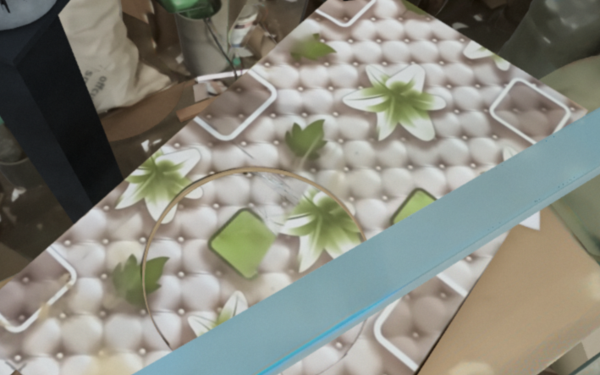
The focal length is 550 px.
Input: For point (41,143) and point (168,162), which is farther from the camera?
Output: Point (41,143).
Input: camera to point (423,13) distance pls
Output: About 80.2cm.
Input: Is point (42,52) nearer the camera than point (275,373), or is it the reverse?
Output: Point (275,373).
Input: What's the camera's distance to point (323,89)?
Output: About 72.2cm.
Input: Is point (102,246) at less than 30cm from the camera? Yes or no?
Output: No.
